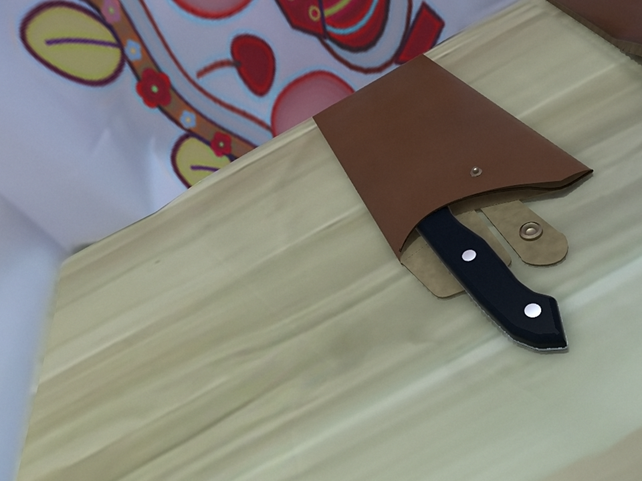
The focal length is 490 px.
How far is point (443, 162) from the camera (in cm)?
32.0
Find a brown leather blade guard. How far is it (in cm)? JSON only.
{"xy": [402, 138], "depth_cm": 36.0}
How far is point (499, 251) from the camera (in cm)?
26.8
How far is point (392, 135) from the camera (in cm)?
36.9
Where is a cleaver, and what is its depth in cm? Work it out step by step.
Pixel: (509, 298)
Opposite edges: (477, 304), (508, 268)
Apparent size = √((508 - 477)² + (304 - 268)²) = 48 px
Real size ≈ 2.5 cm
Depth = focal length · real size / apparent size = 490 · 2.5 / 48 = 25.5 cm
